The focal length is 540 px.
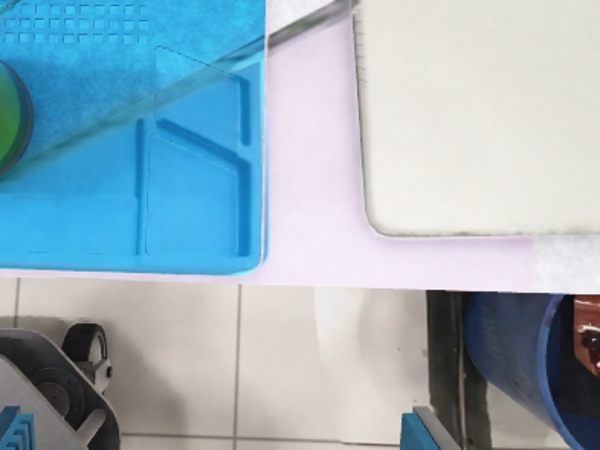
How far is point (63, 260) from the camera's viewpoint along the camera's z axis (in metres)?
0.213

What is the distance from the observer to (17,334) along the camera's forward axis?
0.715 meters

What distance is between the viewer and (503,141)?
0.235 meters

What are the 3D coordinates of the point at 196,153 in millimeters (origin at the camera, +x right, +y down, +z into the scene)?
(-45, -31, 223)

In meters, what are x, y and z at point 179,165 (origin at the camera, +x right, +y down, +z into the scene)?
(-0.052, -0.025, 0.222)

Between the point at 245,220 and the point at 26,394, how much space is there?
498 millimetres

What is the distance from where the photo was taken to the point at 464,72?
23.4cm

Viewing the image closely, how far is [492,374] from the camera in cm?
96.9

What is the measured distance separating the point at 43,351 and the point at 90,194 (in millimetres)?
603

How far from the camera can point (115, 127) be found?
0.715 feet

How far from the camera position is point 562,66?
0.784 ft

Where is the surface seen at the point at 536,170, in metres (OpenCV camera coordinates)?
(0.093, -0.023, 0.236)

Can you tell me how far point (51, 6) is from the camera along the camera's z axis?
0.216 meters

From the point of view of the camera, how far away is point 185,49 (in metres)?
0.223
